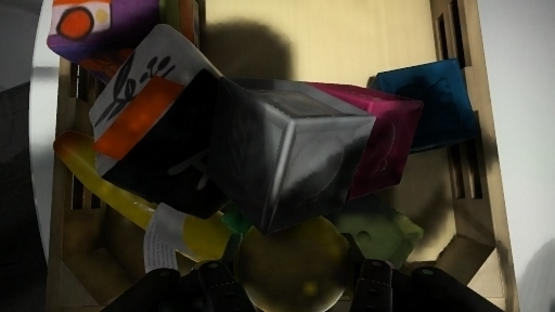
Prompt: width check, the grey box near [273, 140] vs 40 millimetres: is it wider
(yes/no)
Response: Yes.

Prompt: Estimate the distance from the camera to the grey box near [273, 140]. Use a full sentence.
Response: The distance between the lens and the grey box near [273, 140] is 123 millimetres.

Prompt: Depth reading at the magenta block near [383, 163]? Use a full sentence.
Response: Measured from the camera, the magenta block near [383, 163] is 176 millimetres away.

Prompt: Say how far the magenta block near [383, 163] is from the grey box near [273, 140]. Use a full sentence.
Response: The Euclidean distance from the magenta block near [383, 163] to the grey box near [273, 140] measures 82 millimetres.

